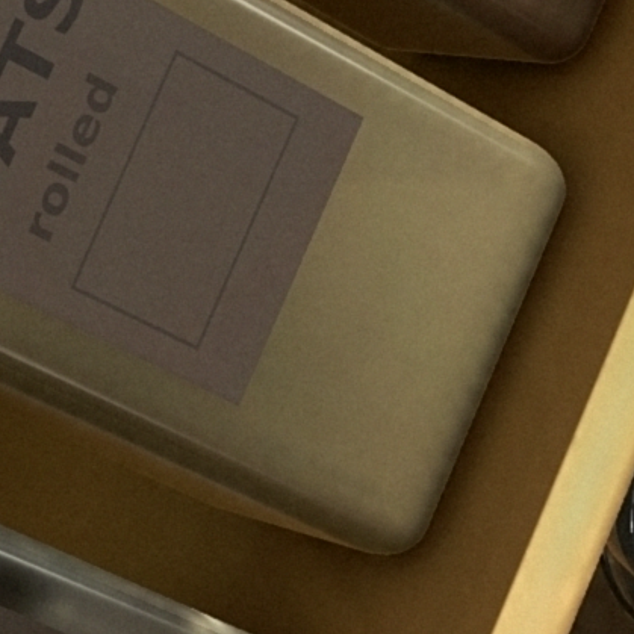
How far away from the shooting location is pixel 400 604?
76.7cm

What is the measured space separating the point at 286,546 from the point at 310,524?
59 millimetres

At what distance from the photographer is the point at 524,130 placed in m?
0.81

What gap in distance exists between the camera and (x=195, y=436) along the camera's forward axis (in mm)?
727

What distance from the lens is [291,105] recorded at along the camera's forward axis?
729 millimetres

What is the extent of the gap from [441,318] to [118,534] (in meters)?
0.15

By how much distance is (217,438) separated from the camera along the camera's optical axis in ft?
2.39

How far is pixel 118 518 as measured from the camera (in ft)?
2.87

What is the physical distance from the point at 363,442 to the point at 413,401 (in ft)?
0.05

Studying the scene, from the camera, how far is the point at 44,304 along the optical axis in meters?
0.70

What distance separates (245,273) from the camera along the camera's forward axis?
72.8 cm

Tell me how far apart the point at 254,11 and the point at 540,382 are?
4.21 inches

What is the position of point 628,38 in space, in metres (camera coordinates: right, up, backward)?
(0.071, 0.064, -0.787)

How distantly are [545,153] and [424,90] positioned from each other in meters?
0.04

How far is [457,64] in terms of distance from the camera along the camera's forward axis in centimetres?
83.8

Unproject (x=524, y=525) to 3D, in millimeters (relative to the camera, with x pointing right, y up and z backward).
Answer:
(45, -45, -744)

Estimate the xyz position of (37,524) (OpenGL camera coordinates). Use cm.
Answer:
(-7.4, -5.5, -90.5)

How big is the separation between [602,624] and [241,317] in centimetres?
40.1
